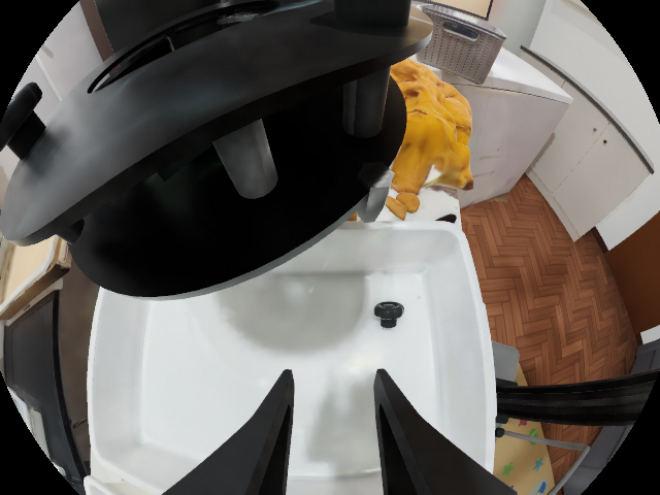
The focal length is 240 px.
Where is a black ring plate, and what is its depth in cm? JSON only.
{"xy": [283, 59], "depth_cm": 3.0}
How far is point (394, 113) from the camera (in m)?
0.089
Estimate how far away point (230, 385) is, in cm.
24.1
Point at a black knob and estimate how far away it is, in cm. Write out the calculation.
Pixel: (392, 309)
Endpoints: (374, 314), (403, 314)
Size in the image = 403 − 374 = 29 px
Physical size ≈ 3.2 cm
Distance from the camera = focal length × physical size / size in the image = 240 × 3.2 / 29 = 26.5 cm
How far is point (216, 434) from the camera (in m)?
0.209
